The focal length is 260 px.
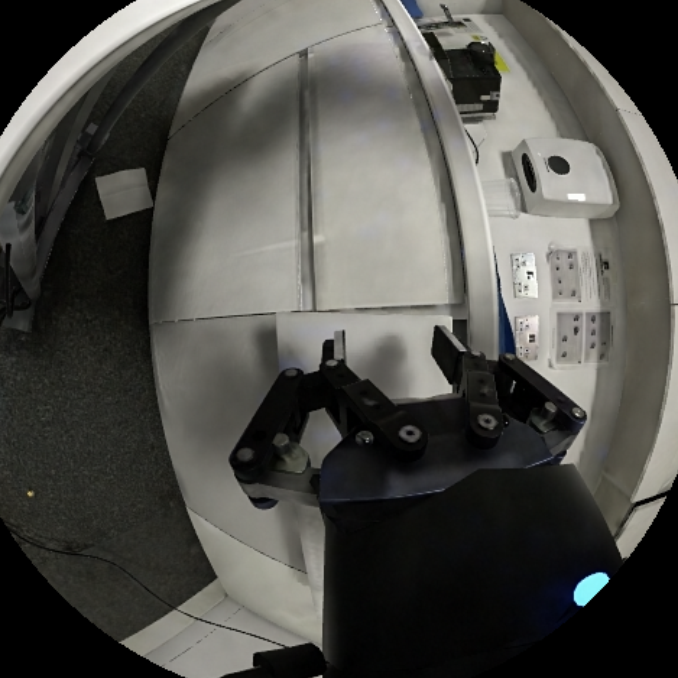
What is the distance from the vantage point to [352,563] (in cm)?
3.7

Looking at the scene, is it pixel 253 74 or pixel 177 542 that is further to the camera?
pixel 177 542

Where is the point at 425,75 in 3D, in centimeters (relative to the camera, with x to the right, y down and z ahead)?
(14.1, -40.1, 23.8)

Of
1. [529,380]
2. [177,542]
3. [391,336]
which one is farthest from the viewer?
[177,542]

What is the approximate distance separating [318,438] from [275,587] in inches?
27.88

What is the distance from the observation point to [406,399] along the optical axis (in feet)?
0.317

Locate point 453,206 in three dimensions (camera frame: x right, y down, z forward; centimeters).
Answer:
(14.8, -16.7, 28.1)

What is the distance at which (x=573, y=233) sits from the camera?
58.2cm

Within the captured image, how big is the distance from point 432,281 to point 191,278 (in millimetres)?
465

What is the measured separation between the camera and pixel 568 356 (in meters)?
0.639

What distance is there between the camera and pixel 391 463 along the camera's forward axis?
0.069m

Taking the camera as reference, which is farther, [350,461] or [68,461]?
[68,461]

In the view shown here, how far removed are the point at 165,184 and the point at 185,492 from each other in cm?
92.0

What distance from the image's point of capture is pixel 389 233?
307mm

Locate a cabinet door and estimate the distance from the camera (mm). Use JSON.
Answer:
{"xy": [227, 70], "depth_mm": 409}

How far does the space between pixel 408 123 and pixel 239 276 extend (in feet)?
1.204

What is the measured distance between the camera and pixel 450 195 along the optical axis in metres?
0.281

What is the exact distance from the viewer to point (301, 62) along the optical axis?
33.8cm
